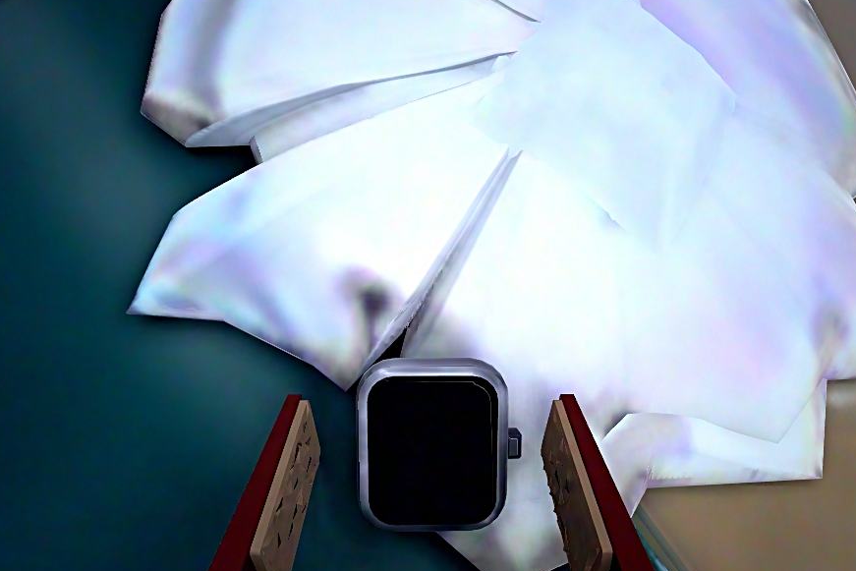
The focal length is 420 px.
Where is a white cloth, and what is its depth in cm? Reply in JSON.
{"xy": [602, 111], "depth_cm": 12.2}
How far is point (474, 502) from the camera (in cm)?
11.9
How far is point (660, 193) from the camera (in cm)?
12.5
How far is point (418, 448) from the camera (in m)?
0.116
